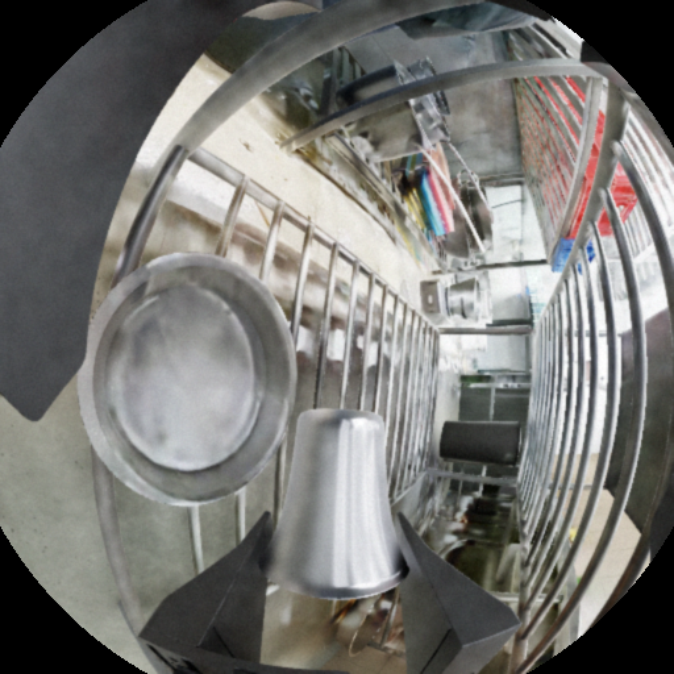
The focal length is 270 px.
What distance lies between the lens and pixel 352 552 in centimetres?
6.9

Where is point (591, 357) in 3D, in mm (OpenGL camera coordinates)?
(388, -31, -273)

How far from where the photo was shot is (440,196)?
0.721 meters

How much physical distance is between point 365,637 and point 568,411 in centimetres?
135.7

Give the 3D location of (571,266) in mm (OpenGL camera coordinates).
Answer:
(453, 136, -359)

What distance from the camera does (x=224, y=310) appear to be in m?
0.296

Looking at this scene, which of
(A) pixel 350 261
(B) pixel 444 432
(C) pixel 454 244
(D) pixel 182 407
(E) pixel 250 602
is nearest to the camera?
(E) pixel 250 602

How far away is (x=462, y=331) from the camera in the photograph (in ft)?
3.670

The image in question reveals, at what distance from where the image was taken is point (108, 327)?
0.533 feet

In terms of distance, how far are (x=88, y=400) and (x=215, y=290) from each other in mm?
184

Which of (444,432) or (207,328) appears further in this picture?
(444,432)

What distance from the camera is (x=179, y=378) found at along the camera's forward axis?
246mm

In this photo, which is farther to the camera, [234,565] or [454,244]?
[454,244]

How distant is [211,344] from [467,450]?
1894 millimetres

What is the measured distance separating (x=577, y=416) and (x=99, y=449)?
2.100 ft

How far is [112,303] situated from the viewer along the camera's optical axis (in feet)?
0.530

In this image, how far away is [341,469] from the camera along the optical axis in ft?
0.278
